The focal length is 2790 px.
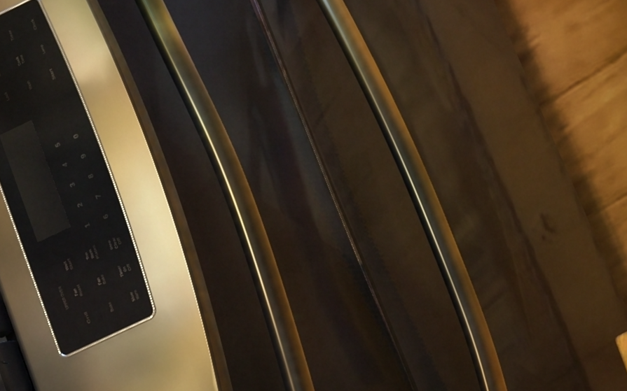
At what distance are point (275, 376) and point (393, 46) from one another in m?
0.558

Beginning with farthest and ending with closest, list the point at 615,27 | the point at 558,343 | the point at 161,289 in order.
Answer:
the point at 615,27 → the point at 558,343 → the point at 161,289

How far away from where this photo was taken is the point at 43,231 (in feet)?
7.446

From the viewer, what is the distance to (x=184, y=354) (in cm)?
221.1

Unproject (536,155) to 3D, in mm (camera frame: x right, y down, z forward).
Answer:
(237, -42, 2950)

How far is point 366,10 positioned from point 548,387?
0.426m

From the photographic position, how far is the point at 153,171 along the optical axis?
88.79 inches

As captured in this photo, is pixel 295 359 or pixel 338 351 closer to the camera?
pixel 295 359

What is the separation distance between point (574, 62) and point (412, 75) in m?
0.299

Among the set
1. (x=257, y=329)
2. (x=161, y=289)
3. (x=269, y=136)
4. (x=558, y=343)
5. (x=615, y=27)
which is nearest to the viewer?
(x=161, y=289)

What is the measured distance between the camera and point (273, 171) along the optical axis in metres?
2.539

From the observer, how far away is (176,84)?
7.831 ft

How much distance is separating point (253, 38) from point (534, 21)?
550mm

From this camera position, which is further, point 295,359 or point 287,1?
point 287,1

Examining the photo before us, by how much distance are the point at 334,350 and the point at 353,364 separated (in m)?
0.025

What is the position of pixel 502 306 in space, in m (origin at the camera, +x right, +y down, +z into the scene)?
(0.185, 0.108, 2.731)

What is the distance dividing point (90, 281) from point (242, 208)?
165 millimetres

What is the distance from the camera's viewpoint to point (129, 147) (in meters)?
2.266

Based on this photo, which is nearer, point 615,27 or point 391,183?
point 391,183

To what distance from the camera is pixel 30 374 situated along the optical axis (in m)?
2.245

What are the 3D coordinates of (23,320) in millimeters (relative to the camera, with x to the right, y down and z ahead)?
(-235, 101, 2257)

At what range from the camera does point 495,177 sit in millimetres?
2854

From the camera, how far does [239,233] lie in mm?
2338
